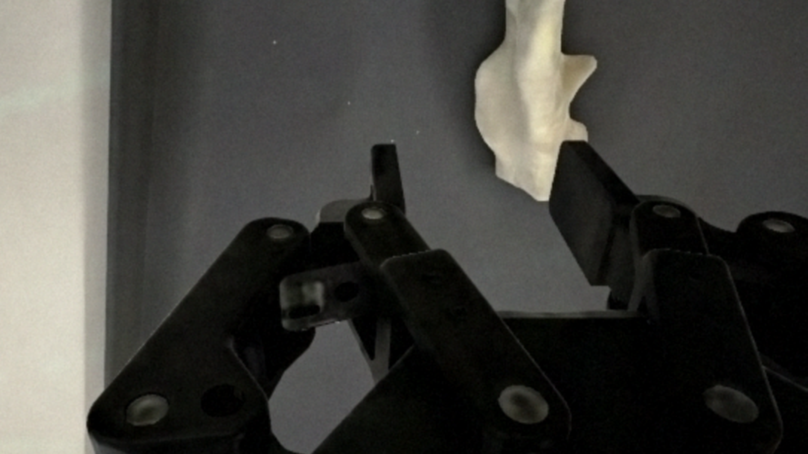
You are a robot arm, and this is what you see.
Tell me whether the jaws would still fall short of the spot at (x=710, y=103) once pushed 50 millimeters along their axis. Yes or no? yes
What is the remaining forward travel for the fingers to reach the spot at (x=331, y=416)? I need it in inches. 3 inches.
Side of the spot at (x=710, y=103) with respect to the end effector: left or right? For the spot at (x=710, y=103), it's right.
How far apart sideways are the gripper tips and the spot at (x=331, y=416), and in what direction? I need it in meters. About 0.04 meters to the left.
